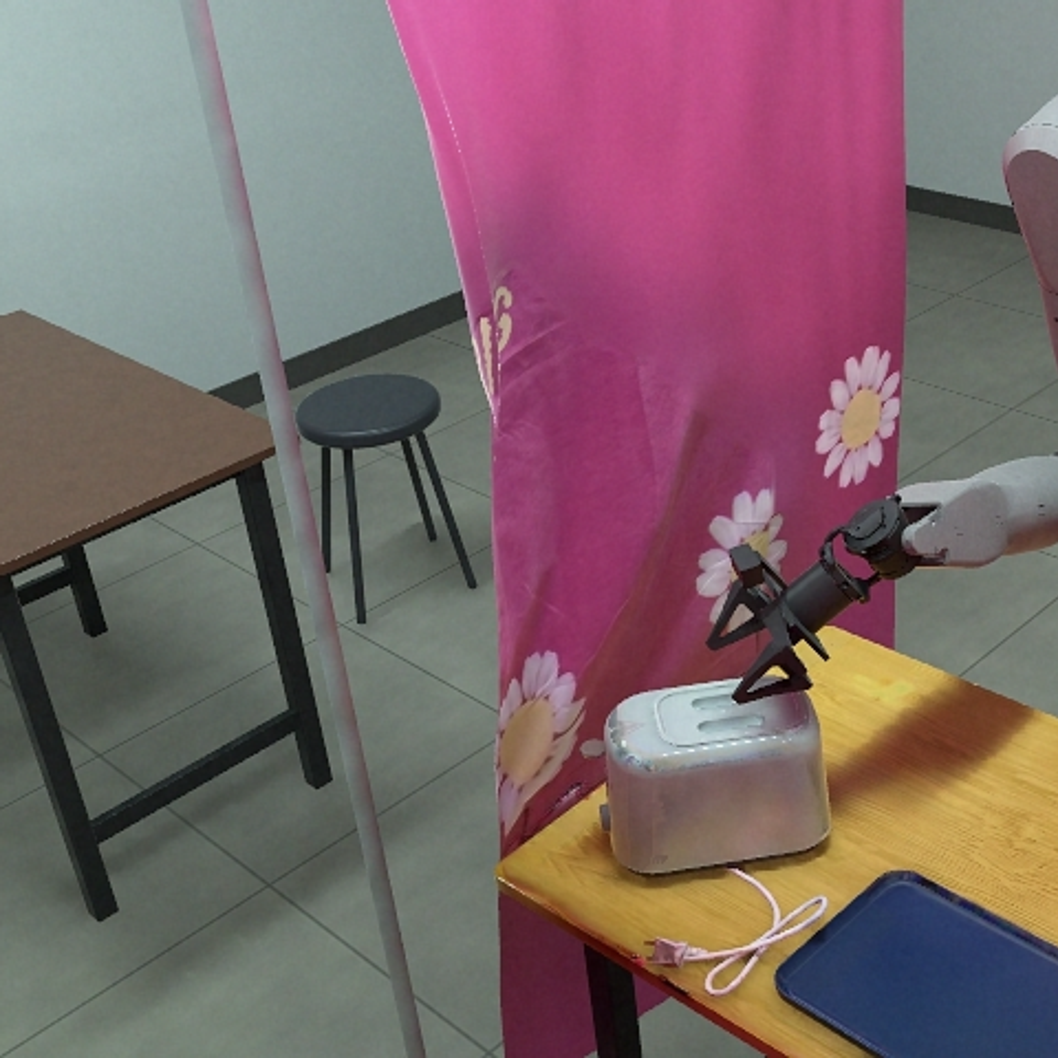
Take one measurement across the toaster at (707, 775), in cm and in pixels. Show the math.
True span ≈ 23.1 cm
Edge pixels: (606, 792), (824, 757)
Span in pixels = √((824 − 606)² + (792 − 757)²) = 221 px
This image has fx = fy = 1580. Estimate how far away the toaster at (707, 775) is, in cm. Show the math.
Distance from the camera = focal length × true span / span in pixels = 1580 × 23.1 / 221 = 165.1 cm
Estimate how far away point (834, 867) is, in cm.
169.1
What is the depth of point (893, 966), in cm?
155.9
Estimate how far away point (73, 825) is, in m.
2.660
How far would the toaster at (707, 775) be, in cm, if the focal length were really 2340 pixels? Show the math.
Distance from the camera = focal length × true span / span in pixels = 2340 × 23.1 / 221 = 244.6 cm
